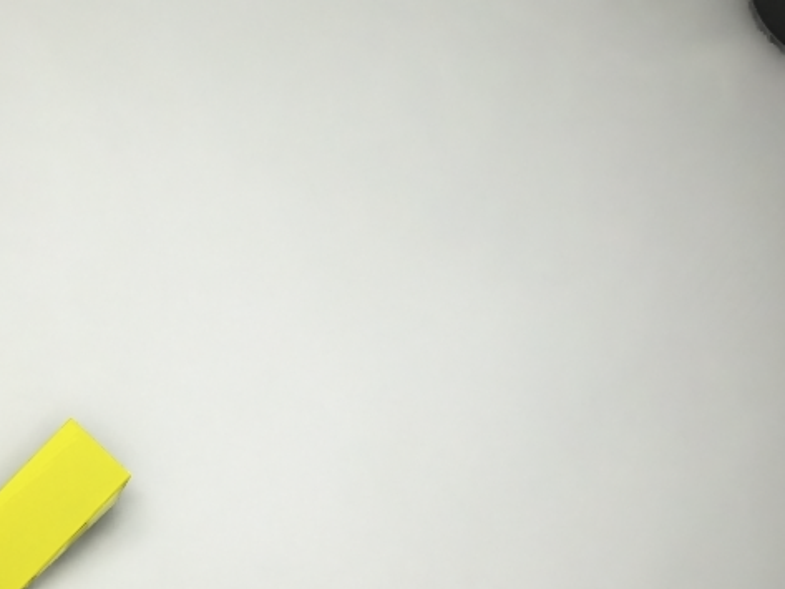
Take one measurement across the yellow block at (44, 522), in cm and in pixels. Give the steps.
True size ≈ 3.0 cm
Opposite edges: (6, 484), (69, 547)
Apparent size = √((69 - 6)² + (547 - 484)²) = 89 px
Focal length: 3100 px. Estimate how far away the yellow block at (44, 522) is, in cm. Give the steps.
Distance = focal length · true size / apparent size = 3100 · 3.0 / 89 = 104.5 cm
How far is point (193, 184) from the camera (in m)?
1.135
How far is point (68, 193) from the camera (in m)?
1.119
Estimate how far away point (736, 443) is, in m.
1.154
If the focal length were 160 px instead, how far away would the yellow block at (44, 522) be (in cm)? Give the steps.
Distance = focal length · true size / apparent size = 160 · 3.0 / 89 = 5.4 cm
